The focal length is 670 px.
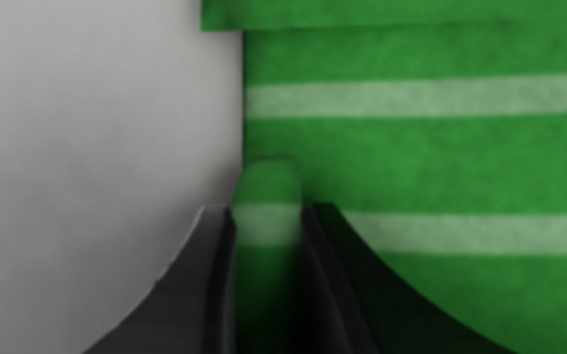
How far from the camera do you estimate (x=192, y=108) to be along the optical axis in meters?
0.142

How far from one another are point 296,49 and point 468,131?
0.037m

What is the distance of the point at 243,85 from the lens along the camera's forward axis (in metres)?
0.136

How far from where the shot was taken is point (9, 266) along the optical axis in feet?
0.476

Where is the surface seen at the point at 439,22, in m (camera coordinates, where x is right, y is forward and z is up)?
(0.029, 0.128, 0.029)

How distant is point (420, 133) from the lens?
12.7 cm

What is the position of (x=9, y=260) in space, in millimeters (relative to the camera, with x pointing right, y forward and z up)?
(-59, 145, -18)

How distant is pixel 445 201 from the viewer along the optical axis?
12.5cm

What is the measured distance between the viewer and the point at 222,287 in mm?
94

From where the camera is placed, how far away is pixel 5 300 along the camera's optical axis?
145 mm

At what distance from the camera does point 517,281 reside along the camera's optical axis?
0.122 meters

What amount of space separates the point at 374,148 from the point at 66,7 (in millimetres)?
75

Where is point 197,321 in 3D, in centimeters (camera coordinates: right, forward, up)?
(-1.1, 8.3, -1.8)

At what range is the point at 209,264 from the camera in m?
0.099
